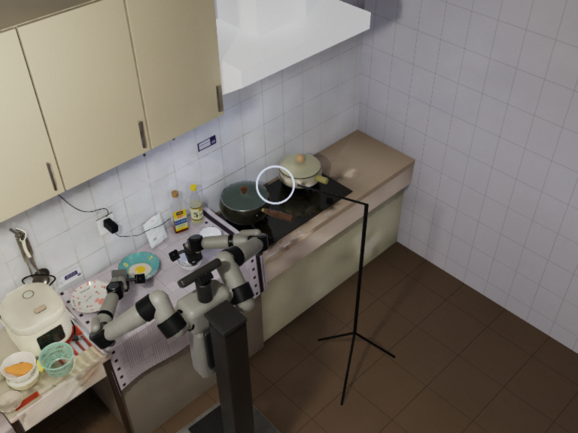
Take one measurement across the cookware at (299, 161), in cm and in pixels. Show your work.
True size ≈ 14.7 cm
Opposite edges: (299, 153), (299, 178)
Apparent size = 178 − 153 = 25 px
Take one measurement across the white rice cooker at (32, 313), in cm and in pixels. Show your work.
True size ≈ 28.6 cm
Opposite edges: (18, 287), (49, 344)
Apparent size = √((49 − 18)² + (344 − 287)²) = 65 px
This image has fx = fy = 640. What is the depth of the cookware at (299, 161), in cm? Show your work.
Distance = focal length × true size ÷ apparent size = 640 × 14.7 ÷ 25 = 376.3 cm
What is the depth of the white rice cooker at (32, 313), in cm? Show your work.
Distance = focal length × true size ÷ apparent size = 640 × 28.6 ÷ 65 = 281.6 cm
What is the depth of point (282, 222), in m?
3.49
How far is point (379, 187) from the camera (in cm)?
377.2
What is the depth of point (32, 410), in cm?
256.5
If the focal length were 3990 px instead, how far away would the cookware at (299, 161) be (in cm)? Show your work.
Distance = focal length × true size ÷ apparent size = 3990 × 14.7 ÷ 25 = 2346.1 cm
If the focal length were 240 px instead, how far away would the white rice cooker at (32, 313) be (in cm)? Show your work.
Distance = focal length × true size ÷ apparent size = 240 × 28.6 ÷ 65 = 105.6 cm
